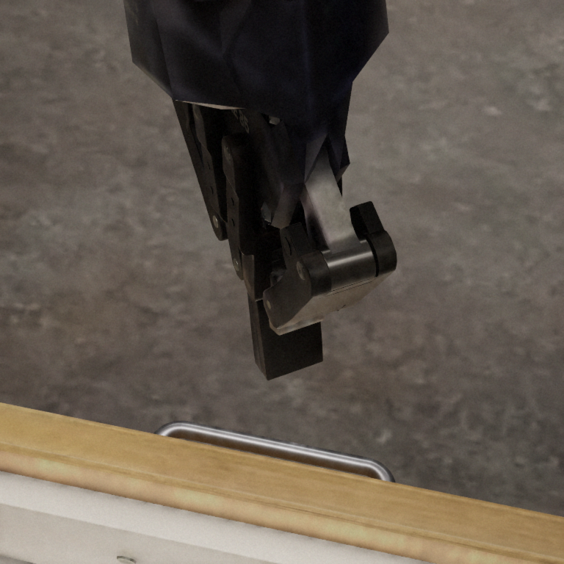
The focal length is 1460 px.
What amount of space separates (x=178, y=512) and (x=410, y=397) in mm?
892

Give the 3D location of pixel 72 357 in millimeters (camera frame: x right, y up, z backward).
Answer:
(-215, -77, -1494)

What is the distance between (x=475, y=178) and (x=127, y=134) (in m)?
0.384

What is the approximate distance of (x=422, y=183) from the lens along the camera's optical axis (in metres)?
1.550

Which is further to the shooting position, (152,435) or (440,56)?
(440,56)

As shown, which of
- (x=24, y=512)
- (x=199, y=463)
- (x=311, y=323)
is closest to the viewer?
(x=311, y=323)

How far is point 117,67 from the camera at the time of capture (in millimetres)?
1648

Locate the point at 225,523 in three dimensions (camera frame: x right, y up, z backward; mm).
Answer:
(-22, -93, -565)

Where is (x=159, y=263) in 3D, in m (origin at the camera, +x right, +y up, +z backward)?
(-0.128, 0.020, -1.533)

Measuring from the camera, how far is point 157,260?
1.535 m

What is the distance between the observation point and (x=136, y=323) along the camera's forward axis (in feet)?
4.936

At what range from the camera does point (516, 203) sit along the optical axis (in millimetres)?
1530

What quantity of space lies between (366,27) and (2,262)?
46.96 inches

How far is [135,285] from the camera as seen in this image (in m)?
1.524

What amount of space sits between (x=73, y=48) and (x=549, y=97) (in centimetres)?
53.9

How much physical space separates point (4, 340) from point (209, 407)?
0.754ft

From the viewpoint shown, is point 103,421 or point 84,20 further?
point 84,20

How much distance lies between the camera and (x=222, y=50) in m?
0.387

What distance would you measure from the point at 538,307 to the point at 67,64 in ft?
1.964

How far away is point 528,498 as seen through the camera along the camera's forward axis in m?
1.390

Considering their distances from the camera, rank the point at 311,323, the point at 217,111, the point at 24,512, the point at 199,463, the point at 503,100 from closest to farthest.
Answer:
the point at 217,111, the point at 311,323, the point at 199,463, the point at 24,512, the point at 503,100

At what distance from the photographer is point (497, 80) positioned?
159.9 centimetres

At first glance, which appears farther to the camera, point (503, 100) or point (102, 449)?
point (503, 100)
